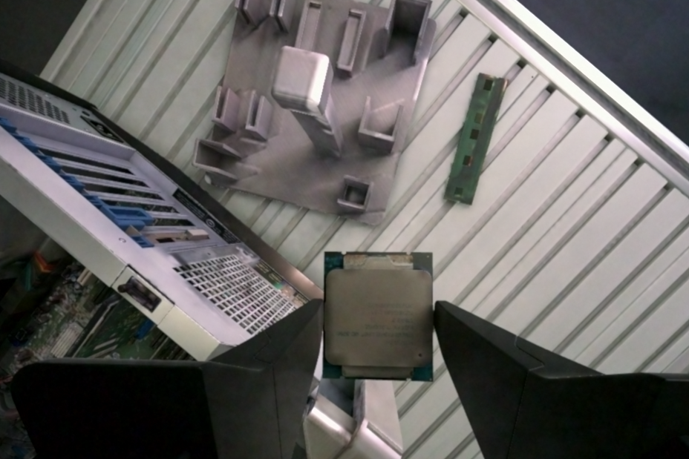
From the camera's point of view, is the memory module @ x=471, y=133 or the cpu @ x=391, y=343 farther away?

The memory module

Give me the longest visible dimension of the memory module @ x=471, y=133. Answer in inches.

5.3 inches

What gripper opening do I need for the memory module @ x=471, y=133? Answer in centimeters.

3.2 centimeters

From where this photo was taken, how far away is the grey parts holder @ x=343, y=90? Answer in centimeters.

28.8 centimeters

